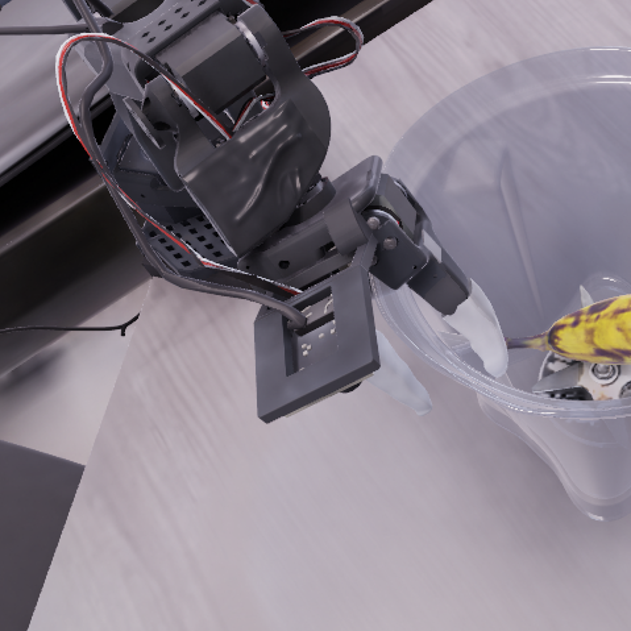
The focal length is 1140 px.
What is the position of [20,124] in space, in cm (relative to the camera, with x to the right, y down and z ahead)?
(-38.2, -24.8, 145.4)

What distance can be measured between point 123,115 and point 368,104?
238 mm

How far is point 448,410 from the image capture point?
26.68 inches

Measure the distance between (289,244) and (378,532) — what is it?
27.2 cm

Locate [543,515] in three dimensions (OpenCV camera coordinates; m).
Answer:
(0.126, 0.111, 0.635)

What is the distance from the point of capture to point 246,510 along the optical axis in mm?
682

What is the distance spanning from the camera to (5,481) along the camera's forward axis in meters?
0.997

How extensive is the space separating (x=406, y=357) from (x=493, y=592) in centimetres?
15.3

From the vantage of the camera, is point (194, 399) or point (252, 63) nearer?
point (252, 63)

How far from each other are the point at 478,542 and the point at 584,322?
5.36 inches

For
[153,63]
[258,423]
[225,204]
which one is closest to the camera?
[153,63]

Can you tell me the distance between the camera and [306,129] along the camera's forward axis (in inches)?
16.98

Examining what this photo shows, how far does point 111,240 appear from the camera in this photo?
1587 mm

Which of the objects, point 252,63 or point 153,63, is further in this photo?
point 252,63

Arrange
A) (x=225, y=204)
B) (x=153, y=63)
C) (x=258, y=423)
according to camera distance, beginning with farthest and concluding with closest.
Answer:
(x=258, y=423), (x=225, y=204), (x=153, y=63)

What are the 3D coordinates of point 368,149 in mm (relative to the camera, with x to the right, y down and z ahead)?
(36, -114, 781)

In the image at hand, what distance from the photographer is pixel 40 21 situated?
151.5cm

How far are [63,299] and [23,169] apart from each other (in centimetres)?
20.4

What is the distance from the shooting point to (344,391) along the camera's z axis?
40.7 cm

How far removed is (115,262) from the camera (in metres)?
1.629

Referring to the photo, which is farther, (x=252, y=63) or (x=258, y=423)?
(x=258, y=423)

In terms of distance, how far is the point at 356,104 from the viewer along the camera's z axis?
0.802m

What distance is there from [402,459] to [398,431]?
0.058 feet
